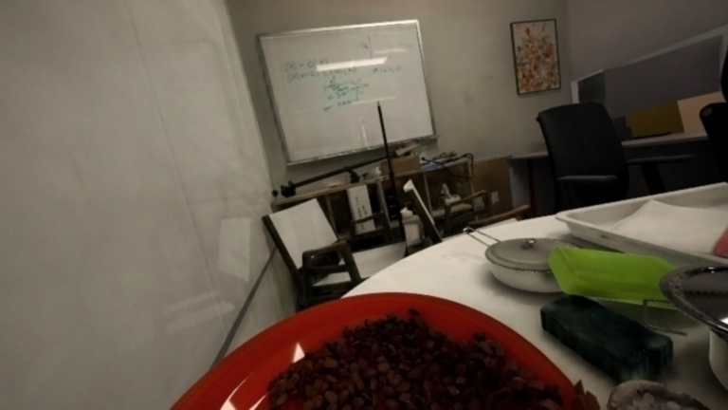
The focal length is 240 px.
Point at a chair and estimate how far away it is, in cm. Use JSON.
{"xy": [312, 220], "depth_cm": 146.0}
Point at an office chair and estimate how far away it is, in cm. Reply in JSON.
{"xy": [595, 165], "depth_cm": 136.6}
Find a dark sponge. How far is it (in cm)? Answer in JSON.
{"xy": [652, 350], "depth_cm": 14.8}
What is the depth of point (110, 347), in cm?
28.8
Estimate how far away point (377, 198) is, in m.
1.668
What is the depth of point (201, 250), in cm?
55.1
